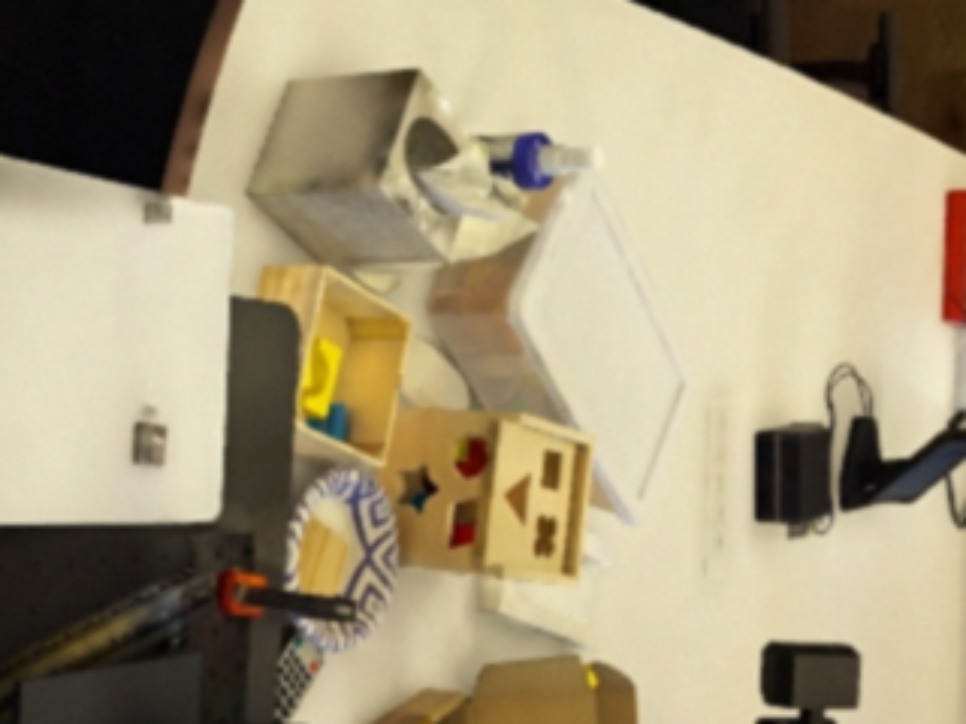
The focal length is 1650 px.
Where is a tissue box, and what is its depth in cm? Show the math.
Position in the image: (351, 191)
Edges: (359, 72), (359, 264)
Span in pixels = 264 - 72 = 192 px
True span ~ 15.8 cm
Distance = focal length * true span / span in pixels = 1650 * 15.8 / 192 = 135.8 cm
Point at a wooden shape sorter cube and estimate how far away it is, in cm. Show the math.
Position in the image: (517, 532)
Edges: (474, 575), (491, 410)
Span in pixels = sqrt((491 - 474)**2 + (575 - 410)**2) = 166 px
True span ~ 14.1 cm
Distance = focal length * true span / span in pixels = 1650 * 14.1 / 166 = 140.2 cm
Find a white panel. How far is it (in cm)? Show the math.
Position in the image: (10, 333)
Edges: (13, 524), (32, 163)
Span in pixels = sqrt((32 - 13)**2 + (524 - 163)**2) = 361 px
True span ~ 19.9 cm
Distance = focal length * true span / span in pixels = 1650 * 19.9 / 361 = 91.0 cm
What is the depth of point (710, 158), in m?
2.102
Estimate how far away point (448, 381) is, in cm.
156.8
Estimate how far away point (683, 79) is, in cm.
202.8
